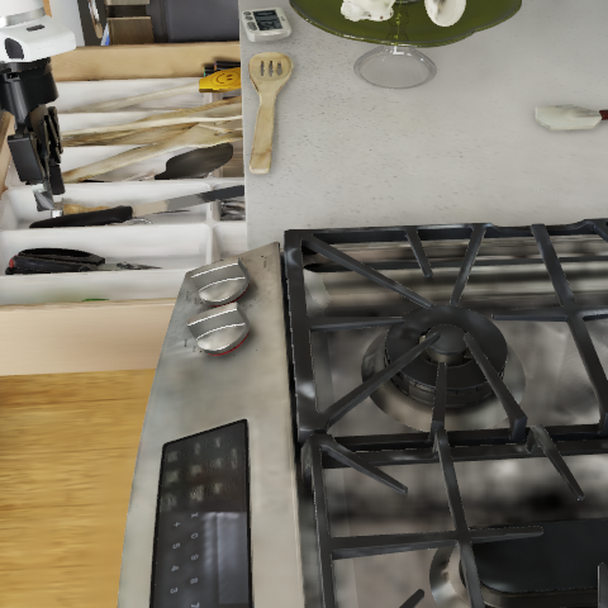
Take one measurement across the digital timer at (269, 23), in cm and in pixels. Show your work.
Physical span ≈ 6.3 cm
Opposite edges: (244, 26), (288, 22)
Span in pixels = √((288 - 244)² + (26 - 22)²) = 44 px
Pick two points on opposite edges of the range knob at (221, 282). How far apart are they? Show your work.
Physical span ≈ 5.5 cm
Opposite edges: (197, 291), (249, 273)
Span in pixels = √((249 - 197)² + (291 - 273)²) = 55 px
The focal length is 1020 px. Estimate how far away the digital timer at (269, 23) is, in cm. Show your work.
Depth = focal length · physical span / span in pixels = 1020 · 6.3 / 44 = 146.0 cm
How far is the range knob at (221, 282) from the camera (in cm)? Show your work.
Depth = focal length · physical span / span in pixels = 1020 · 5.5 / 55 = 102.0 cm
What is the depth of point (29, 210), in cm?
139.1
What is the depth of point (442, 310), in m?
1.007
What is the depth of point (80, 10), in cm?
298.4
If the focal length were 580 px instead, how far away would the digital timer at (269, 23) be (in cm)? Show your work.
Depth = focal length · physical span / span in pixels = 580 · 6.3 / 44 = 83.0 cm
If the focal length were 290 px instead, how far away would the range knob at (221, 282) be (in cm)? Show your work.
Depth = focal length · physical span / span in pixels = 290 · 5.5 / 55 = 29.0 cm
